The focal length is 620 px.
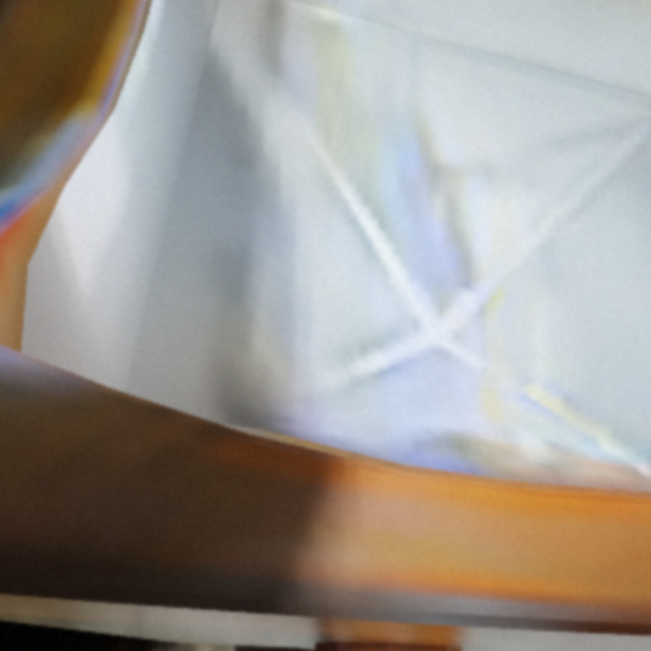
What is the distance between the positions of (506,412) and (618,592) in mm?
33

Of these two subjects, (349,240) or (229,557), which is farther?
(349,240)

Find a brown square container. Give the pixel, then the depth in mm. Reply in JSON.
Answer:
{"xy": [56, 353], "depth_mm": 41}

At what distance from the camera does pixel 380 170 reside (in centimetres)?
8.6

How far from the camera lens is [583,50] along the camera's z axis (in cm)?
8.7

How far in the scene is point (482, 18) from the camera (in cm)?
8.5

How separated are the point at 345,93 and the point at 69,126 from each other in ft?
0.16

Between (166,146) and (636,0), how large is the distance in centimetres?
6.2

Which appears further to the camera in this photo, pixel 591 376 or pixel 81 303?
pixel 591 376

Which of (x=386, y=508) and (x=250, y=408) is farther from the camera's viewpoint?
(x=250, y=408)

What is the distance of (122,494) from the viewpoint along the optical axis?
3.2 centimetres

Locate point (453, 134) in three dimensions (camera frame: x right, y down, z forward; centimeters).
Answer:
(1.8, -2.5, 8.7)

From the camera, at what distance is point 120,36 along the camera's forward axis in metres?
0.05

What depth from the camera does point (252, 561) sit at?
0.03m

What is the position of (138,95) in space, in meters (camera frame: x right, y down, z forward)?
(-0.015, -0.018, 0.055)

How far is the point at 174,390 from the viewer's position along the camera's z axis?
0.189ft

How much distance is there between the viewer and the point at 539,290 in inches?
3.25

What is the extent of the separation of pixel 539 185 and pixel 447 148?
0.046ft
